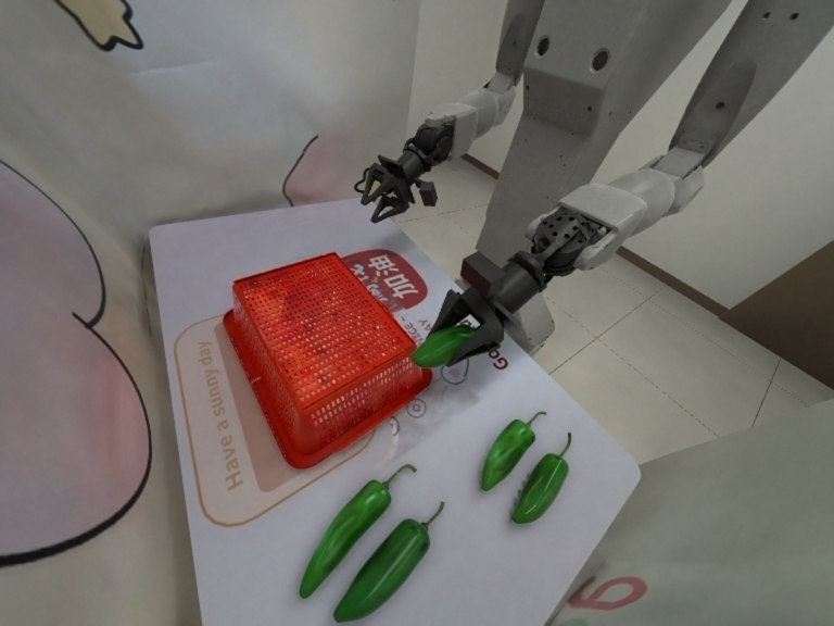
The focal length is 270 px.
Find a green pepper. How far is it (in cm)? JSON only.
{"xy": [541, 478], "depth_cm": 38.2}
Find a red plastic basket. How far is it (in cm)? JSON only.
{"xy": [308, 441], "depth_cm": 36.7}
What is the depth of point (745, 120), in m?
0.468
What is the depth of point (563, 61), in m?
0.507
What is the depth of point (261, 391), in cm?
43.2
